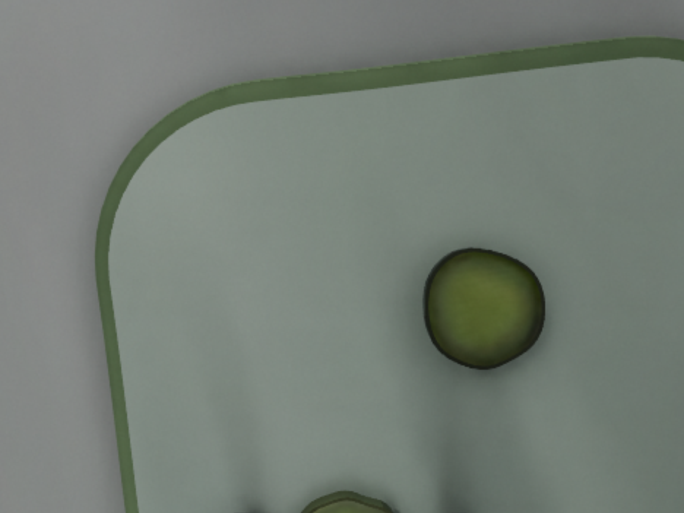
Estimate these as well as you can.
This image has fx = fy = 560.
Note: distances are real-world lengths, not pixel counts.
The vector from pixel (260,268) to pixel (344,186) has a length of 3.2 cm.
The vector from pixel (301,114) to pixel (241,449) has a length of 9.4 cm.
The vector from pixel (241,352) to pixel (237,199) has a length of 4.2 cm.
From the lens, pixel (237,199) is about 15.5 cm away.
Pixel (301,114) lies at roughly 15.5 cm from the camera.
